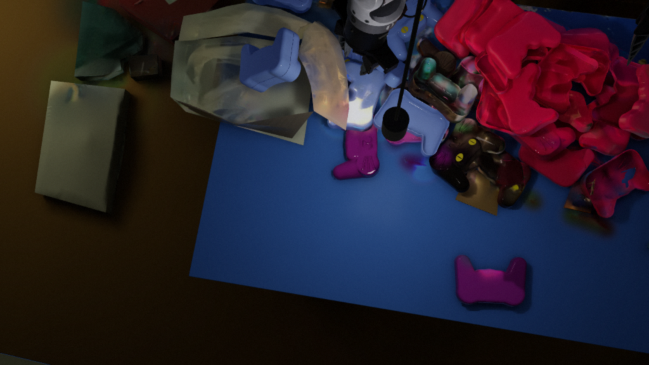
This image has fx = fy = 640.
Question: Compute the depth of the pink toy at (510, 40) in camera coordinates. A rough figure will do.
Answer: roughly 1.1 m

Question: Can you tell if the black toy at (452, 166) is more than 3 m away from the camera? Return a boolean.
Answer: false

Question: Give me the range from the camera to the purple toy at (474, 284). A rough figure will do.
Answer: roughly 1.1 m

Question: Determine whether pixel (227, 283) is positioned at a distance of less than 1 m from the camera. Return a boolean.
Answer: false

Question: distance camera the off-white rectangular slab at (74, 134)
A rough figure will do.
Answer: roughly 1.7 m

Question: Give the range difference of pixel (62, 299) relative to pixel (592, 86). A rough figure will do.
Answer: roughly 0.5 m

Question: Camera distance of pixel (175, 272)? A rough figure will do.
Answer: roughly 1.7 m

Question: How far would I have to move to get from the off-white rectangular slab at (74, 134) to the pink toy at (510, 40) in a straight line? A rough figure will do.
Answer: roughly 1.1 m

